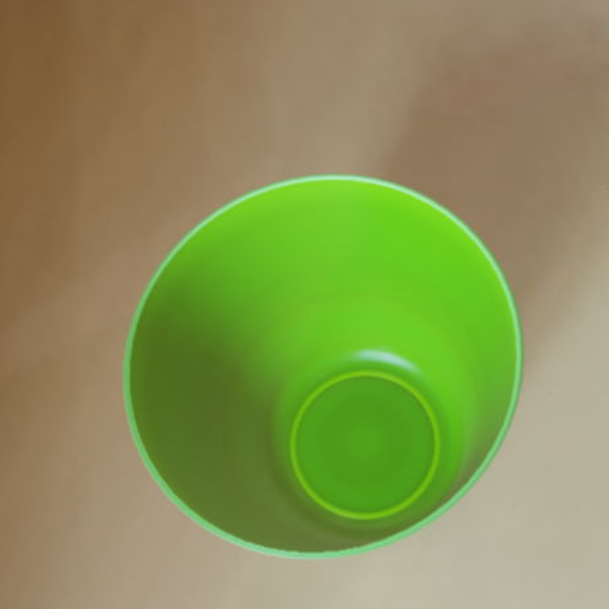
Operator: Which has more distance from the camera: the point at x=466, y=584 or the point at x=113, y=176?
Robot: point at x=113, y=176
Operator: Which has more distance from the camera: the point at x=12, y=231 or the green plastic cup seen at x=280, y=341?
Robot: point at x=12, y=231
Operator: Which has more distance from the camera: the point at x=530, y=398 or the point at x=603, y=9?
Robot: point at x=603, y=9
Operator: Which has more distance from the camera: the point at x=297, y=62 or the point at x=529, y=580?
Robot: point at x=297, y=62
Operator: For the log: distance between the point at x=297, y=62 and the green plastic cup seen at x=280, y=341? Measure in cm. Leave out the unit.
Robot: 12.3
Operator: Please estimate how far the point at x=12, y=231 lies from the point at x=113, y=176. Measure in cm. Leave out the unit.
Robot: 4.3
